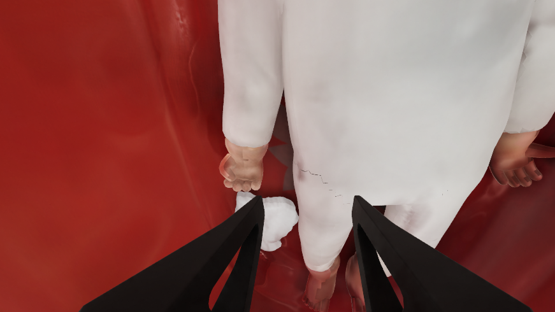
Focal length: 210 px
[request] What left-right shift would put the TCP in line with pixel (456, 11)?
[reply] right by 6.6 centimetres
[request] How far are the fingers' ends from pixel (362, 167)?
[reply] about 4.7 centimetres
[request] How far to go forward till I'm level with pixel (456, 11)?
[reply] about 3.6 centimetres
